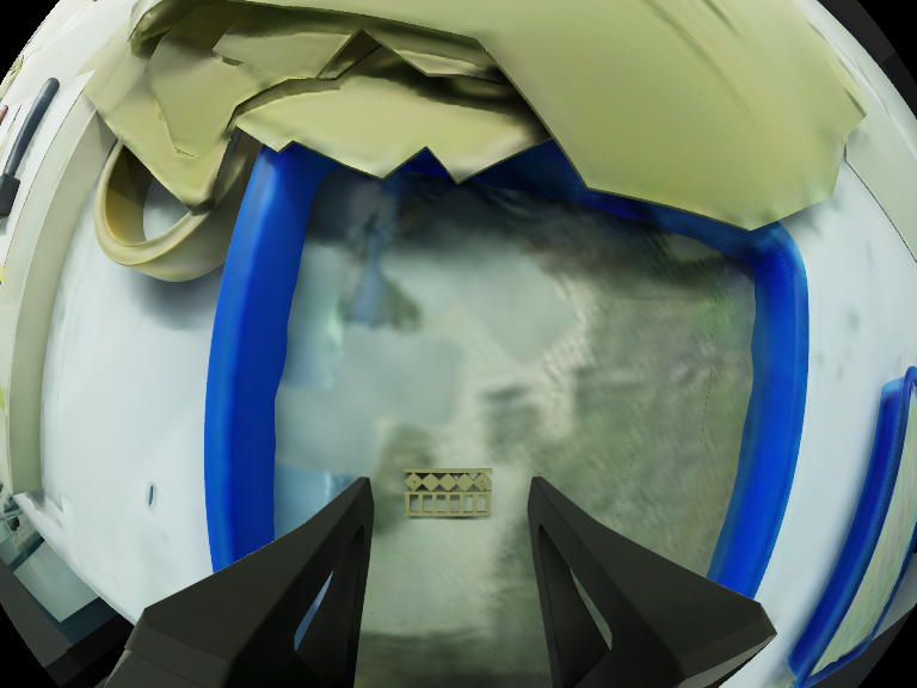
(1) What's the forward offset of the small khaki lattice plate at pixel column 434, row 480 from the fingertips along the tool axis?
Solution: ~0.006 m
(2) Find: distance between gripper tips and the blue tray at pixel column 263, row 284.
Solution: ~0.085 m
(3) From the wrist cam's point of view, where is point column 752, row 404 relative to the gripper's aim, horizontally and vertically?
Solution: right: 0.128 m, then up: 0.013 m
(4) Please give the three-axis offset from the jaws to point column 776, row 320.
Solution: right: 0.136 m, then up: 0.048 m, then forward: 0.024 m
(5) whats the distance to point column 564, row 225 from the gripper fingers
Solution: ~0.097 m
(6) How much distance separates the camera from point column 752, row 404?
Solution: ~0.118 m
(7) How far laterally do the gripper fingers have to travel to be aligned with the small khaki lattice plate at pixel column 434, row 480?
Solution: left: 0.005 m
